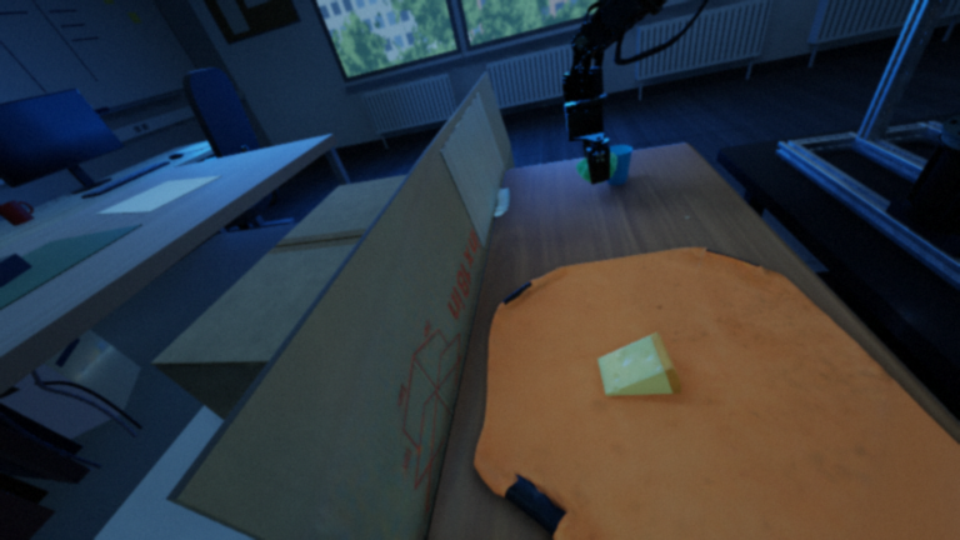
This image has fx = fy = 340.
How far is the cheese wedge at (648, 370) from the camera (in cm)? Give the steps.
True span ≈ 5.7 cm
Opposite edges: (605, 389), (672, 361)
Apparent span = √((672 − 605)² + (389 − 361)²) = 73 px
Distance = focal length × true span / apparent span = 340 × 5.7 / 73 = 26.5 cm
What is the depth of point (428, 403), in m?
0.276
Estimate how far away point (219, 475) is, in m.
0.131
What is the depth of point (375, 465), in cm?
20.9
